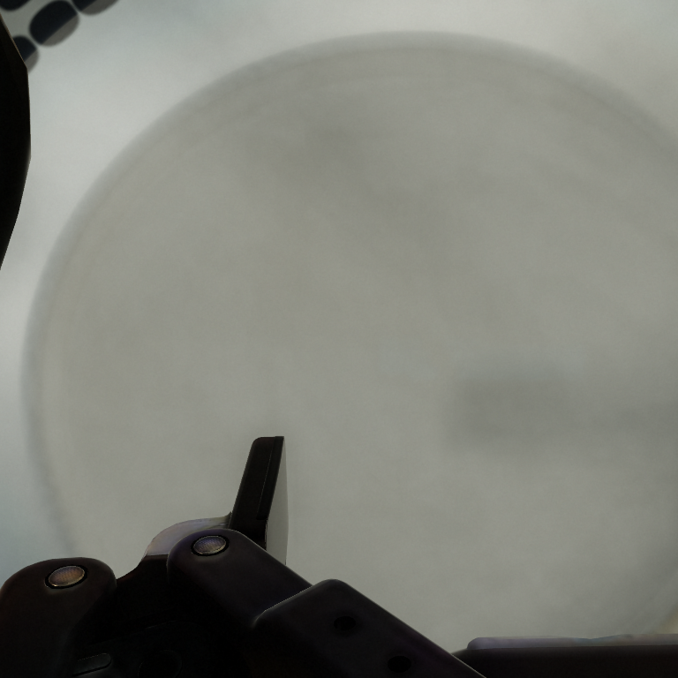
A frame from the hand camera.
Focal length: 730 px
Measured only along the gripper's pointing direction, how far away from the fingertips is point <603, 94>? Measure in cm.
The gripper's remaining advance to be level with point <603, 94> is 1.9 cm.
Tell me how to nudge the arm so it's aiming right at point <437, 500>. Measure in cm.
Lining up the fingers on point <437, 500> means moving them 0.9 cm to the left and 2.2 cm down.
How do I reposition the tool tip sideways and up or down so it's aimed at point <603, 94>? Measure in cm.
Along its own axes, the gripper should go toward point <603, 94> by 2.6 cm to the right and 7.7 cm up.
Work out how far left or right point <81, 129> is from the claw. Measure in cm.
The off-center distance of point <81, 129> from the gripper centerline is 8.6 cm to the left.
How much up-down offset separates point <81, 129> from the TCP's approach line in the tool frame? Measure in cm.
In the wrist view, the vertical jog that puts the tool tip in line with point <81, 129> is 7.0 cm up.
